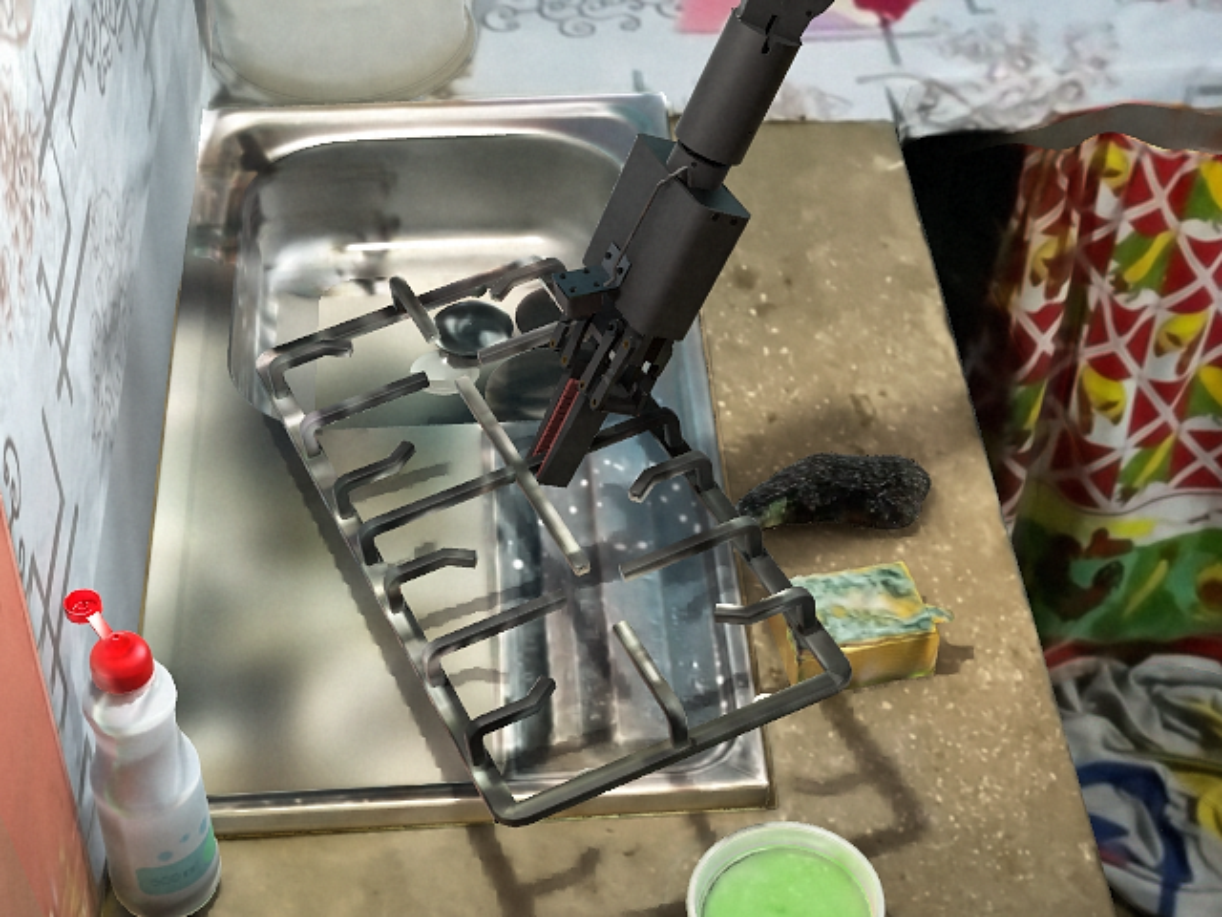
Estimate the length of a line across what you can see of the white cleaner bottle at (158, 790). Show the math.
True span ≈ 6.3 cm
Opposite edges: (95, 803), (202, 781)
Apparent span = √((202 − 95)² + (803 − 781)²) = 109 px
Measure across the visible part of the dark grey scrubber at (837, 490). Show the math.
True span ≈ 13.2 cm
Opposite edges: (750, 490), (929, 490)
Apparent span = 929 − 750 = 179 px
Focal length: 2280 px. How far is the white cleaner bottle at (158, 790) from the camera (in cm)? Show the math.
Depth = focal length × true span ÷ apparent span = 2280 × 6.3 ÷ 109 = 131.8 cm
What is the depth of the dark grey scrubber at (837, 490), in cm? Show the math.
Depth = focal length × true span ÷ apparent span = 2280 × 13.2 ÷ 179 = 168.1 cm
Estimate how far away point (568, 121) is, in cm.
201.2
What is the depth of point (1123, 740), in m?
2.57
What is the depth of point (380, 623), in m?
1.57
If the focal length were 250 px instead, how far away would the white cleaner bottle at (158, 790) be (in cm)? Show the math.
Depth = focal length × true span ÷ apparent span = 250 × 6.3 ÷ 109 = 14.4 cm
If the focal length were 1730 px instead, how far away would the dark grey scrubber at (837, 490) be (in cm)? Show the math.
Depth = focal length × true span ÷ apparent span = 1730 × 13.2 ÷ 179 = 127.6 cm
